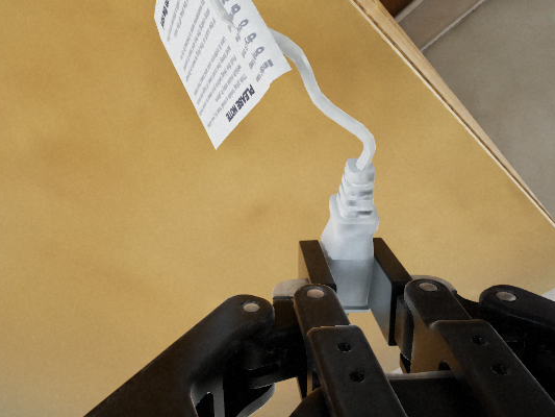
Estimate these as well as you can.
From the white cord label at column 228, row 72 to the spot at column 61, row 303 it is 25.2 centimetres.
From the spot at column 121, row 160 to the spot at column 31, row 192 it is 5.9 centimetres.
The spot at column 51, row 286 has a depth from the camera of 30.4 centimetres.
